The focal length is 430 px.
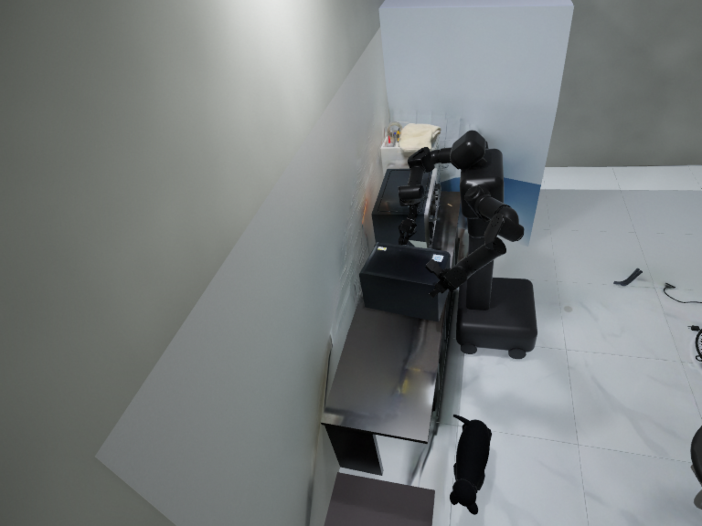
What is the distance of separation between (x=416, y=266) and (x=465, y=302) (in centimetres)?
65.1

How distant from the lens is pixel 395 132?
2.863m

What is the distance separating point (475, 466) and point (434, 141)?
190.5cm

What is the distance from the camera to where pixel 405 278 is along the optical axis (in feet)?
7.090

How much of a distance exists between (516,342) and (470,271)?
0.957 metres

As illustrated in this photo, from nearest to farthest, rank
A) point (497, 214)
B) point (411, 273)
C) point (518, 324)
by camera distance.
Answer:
point (497, 214)
point (411, 273)
point (518, 324)

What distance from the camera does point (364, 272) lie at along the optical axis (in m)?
2.237

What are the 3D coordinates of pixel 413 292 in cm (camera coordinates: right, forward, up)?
(31.8, 218.5, -15.1)

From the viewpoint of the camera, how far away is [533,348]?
2550 mm

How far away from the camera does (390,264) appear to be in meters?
2.255

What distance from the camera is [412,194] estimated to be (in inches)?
89.33

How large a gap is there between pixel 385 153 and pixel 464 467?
1.895m

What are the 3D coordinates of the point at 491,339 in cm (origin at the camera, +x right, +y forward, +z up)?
(83.3, 255.6, -45.3)

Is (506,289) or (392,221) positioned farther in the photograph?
(506,289)

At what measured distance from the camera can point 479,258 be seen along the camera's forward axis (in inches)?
69.27

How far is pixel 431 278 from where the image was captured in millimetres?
2133

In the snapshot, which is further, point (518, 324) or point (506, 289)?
point (506, 289)
